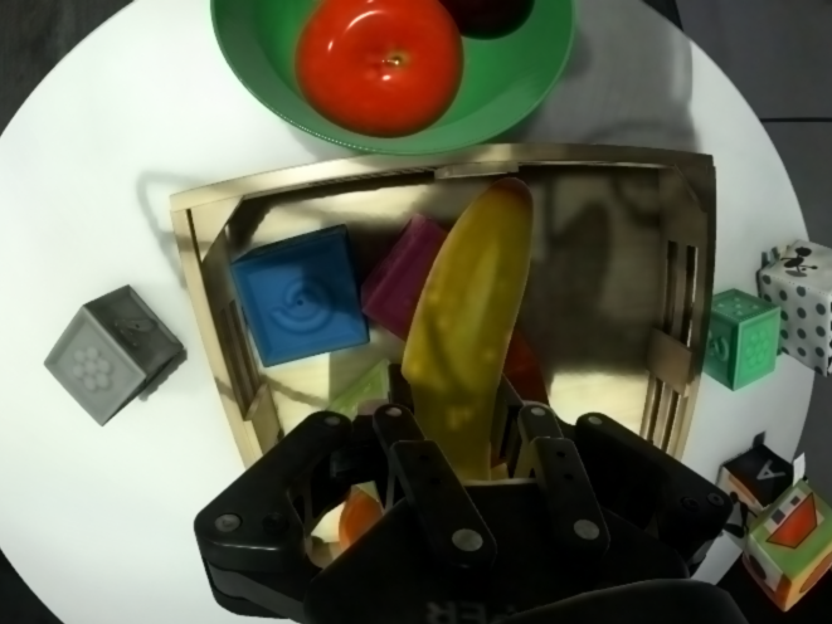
required lateral move for the blue block seen at [322, 283]: left
the gray block seen at [108, 325] distance from fingertips: 18 cm
fingertips → the red fruit seen at [388, 78]: 13 cm
up-down alignment to the blue block seen at [322, 283], tool frame: 3 cm up
